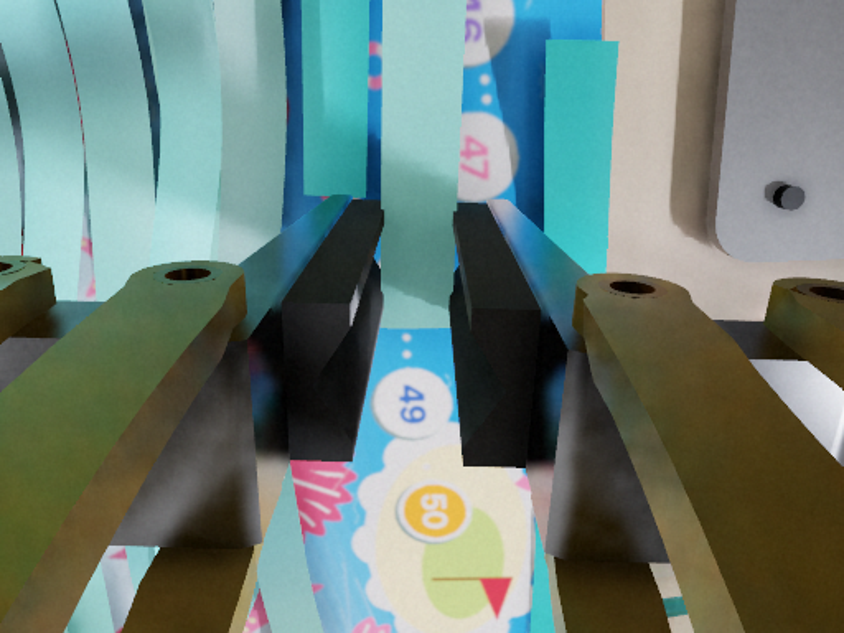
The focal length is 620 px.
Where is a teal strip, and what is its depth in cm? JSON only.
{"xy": [327, 30], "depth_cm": 14.1}
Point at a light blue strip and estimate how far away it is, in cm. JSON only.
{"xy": [422, 198], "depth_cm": 11.9}
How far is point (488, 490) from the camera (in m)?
0.18
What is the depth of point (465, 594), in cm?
18.9
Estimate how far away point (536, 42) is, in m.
0.14
